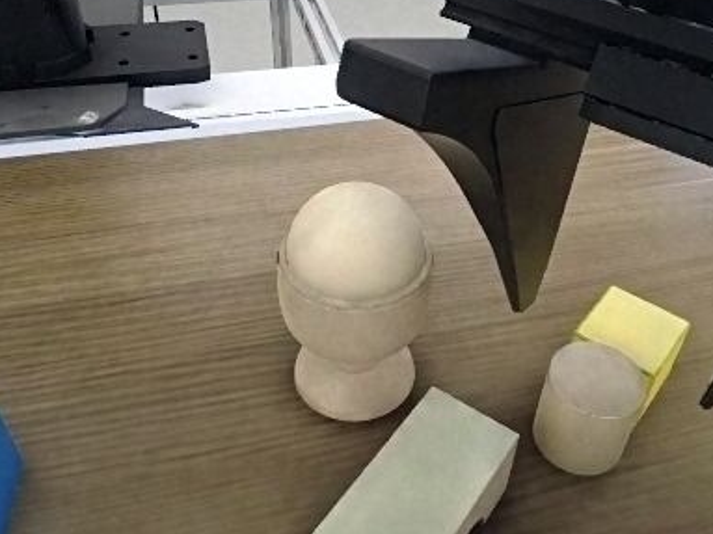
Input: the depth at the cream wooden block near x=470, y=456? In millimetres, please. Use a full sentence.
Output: Along the camera's viewing axis, the cream wooden block near x=470, y=456 is 199 mm out.
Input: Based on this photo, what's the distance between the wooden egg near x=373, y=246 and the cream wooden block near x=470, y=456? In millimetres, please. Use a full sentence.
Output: The distance of the wooden egg near x=373, y=246 from the cream wooden block near x=470, y=456 is about 63 mm.
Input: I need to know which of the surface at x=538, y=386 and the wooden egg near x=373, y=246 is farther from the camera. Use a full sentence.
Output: Comparing the surface at x=538, y=386 with the wooden egg near x=373, y=246, the object at greater depth is the surface at x=538, y=386.
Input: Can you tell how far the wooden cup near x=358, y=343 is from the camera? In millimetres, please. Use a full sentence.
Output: The distance from the camera to the wooden cup near x=358, y=343 is 210 mm.
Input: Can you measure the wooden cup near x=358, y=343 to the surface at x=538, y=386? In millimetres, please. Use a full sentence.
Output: The wooden cup near x=358, y=343 and the surface at x=538, y=386 are 79 mm apart.
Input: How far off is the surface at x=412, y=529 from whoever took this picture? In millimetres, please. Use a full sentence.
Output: From the viewpoint of this photo, the surface at x=412, y=529 is 184 mm away.
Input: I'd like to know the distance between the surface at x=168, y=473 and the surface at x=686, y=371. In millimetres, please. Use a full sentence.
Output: The segment joining the surface at x=168, y=473 and the surface at x=686, y=371 has a length of 181 mm.
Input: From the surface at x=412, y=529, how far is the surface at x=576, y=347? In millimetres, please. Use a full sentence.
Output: The distance from the surface at x=412, y=529 to the surface at x=576, y=347 is 80 mm.
